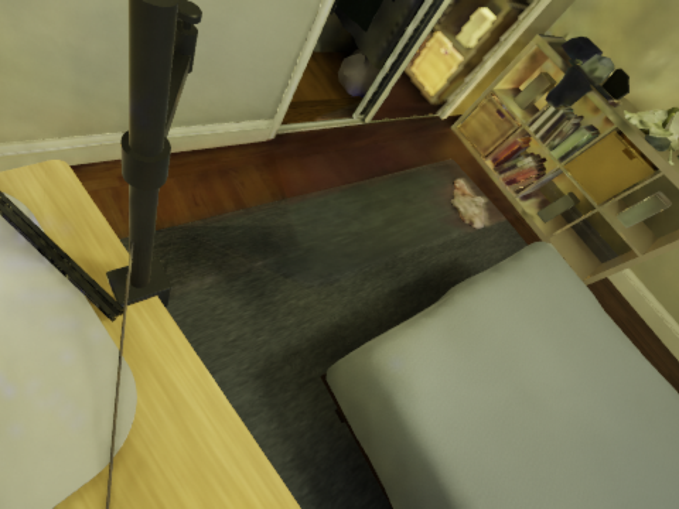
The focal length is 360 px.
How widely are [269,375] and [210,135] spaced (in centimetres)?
111.0

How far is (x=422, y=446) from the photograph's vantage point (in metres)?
0.881

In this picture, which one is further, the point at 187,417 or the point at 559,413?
the point at 559,413

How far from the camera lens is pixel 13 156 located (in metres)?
1.153

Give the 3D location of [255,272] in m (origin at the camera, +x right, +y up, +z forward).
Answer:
(-0.361, -0.074, 1.480)

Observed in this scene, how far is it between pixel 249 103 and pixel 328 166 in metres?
0.579

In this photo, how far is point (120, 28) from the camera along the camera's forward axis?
1.035 m

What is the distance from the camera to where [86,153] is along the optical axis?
1319 millimetres

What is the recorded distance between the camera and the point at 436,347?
3.366 ft

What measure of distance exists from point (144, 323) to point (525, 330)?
1.138 m

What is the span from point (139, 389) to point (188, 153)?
1.406 m

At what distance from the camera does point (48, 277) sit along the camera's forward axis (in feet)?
1.537

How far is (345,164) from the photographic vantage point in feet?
6.938

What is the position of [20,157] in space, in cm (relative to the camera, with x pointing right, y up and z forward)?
(-114.8, 34.8, 117.3)

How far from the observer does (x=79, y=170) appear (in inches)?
52.44

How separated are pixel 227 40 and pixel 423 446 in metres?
1.438

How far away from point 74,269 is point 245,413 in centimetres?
89.1

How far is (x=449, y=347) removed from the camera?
1.050m

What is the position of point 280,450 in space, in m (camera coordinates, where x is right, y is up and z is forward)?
(-0.205, -0.660, 1.198)

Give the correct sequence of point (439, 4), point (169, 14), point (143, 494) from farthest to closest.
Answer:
1. point (439, 4)
2. point (143, 494)
3. point (169, 14)

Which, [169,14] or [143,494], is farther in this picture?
[143,494]

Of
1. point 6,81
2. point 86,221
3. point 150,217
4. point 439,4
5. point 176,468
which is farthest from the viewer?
point 439,4

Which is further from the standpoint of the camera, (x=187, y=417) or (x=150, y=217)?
(x=187, y=417)
